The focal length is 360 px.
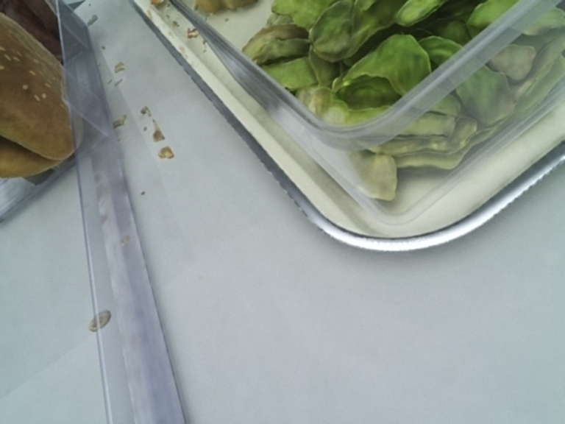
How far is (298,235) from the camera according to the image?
128 mm

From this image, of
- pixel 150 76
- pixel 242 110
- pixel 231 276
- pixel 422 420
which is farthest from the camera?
pixel 150 76

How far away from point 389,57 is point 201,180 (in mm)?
95

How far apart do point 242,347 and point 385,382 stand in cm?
4.6

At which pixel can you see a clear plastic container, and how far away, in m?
(377, 160), 0.079 m

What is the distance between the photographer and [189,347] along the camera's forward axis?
0.410 feet

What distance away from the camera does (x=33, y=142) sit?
0.171 metres

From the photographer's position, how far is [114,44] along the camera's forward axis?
280 mm

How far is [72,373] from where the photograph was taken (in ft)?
0.465

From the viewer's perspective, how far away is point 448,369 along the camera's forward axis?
9.0 centimetres

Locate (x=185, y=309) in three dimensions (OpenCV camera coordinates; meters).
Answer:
(-0.036, 0.036, 0.133)

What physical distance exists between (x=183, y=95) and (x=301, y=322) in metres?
0.148

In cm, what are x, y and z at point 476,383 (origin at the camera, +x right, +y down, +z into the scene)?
(4.6, 4.1, 8.7)

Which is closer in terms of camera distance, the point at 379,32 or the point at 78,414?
the point at 379,32

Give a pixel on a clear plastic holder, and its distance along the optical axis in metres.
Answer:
(146,376), 0.107 metres

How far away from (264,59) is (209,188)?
59mm

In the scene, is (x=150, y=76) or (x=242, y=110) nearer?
(x=242, y=110)

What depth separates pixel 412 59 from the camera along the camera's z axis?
100 mm

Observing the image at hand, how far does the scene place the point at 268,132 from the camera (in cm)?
15.2
